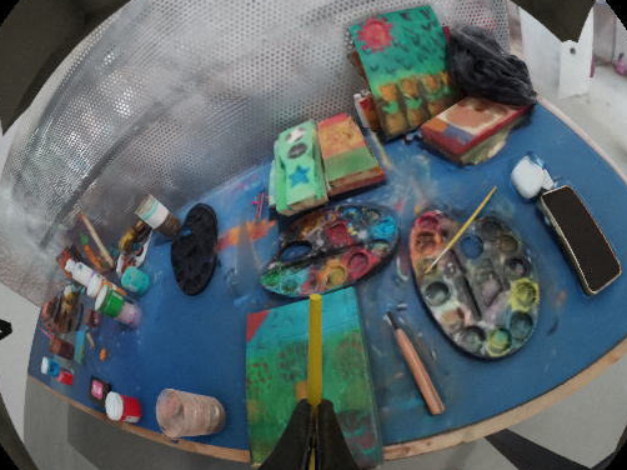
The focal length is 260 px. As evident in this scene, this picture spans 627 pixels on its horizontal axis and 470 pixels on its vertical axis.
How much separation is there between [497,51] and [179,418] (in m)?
0.779

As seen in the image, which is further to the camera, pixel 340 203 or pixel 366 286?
pixel 340 203

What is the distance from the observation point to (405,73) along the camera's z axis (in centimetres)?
39.2

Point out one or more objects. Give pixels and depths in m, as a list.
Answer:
- translucent ribbed cup [192, 420]: 0.236 m
- colourful paint palette [335, 261]: 0.353 m
- multicoloured rectangular block [339, 140]: 0.450 m
- green flower board [407, 55]: 0.376 m
- yellow handled paintbrush [315, 313]: 0.066 m
- dirty paint palette [508, 303]: 0.224 m

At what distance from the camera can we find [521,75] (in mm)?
280

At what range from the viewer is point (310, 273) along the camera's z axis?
360 millimetres

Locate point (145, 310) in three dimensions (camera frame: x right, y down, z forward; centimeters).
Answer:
(-39.3, 17.7, 49.9)

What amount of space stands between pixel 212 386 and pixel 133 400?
221 millimetres

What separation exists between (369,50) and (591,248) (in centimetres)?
47.0

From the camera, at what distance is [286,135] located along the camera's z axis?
1.628 feet

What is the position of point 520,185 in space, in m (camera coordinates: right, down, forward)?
(0.287, -0.068, 0.274)

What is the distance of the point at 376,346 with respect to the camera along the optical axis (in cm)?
27.7

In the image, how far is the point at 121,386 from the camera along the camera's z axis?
0.405m

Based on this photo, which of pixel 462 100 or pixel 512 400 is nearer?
pixel 512 400

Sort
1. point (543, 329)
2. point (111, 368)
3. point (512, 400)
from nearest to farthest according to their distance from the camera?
point (512, 400)
point (543, 329)
point (111, 368)

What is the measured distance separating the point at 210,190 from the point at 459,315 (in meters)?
0.620

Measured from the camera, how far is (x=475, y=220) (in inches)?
11.54

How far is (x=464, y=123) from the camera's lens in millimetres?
357
